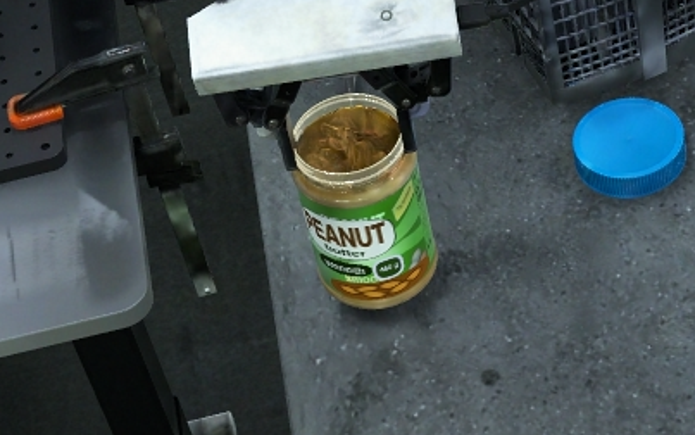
1. Camera-to-peanut butter jar at column 357, row 201 range in feet? Roughly is fine.
4 ft
2. In this image, which is closer: the spot at column 64, row 403 or the spot at column 344, row 375?
the spot at column 344, row 375
3. The blue jar lid at column 635, row 164 is how far from the camera in feet? Roughly is fine.
4 ft
